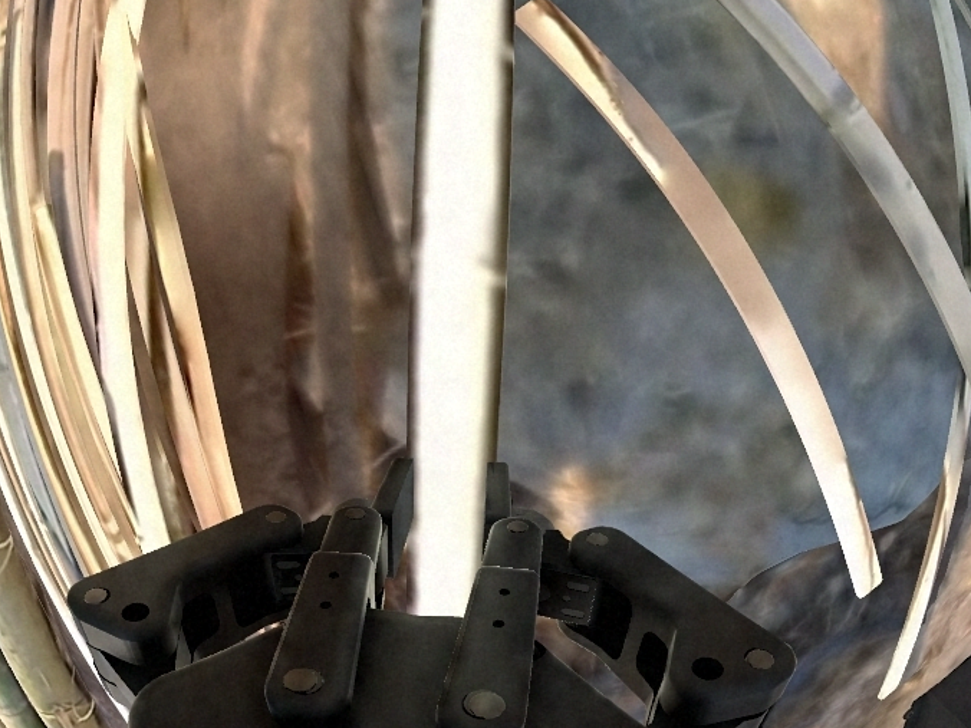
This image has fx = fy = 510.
Tell the distance of the fingers tips to the loose split bamboo strip at (62, 177). Use mm. Just the number.
320

Are my finger tips less than 480 millimetres off from the single bamboo strip at (889, 180)?
Yes.

Relative to where the hand is now, is the pale strip at (941, 20) left or right?
right

Advance the TCP 200 millimetres along its approach direction: would it remain short of the pale strip at (941, 20)?
No.

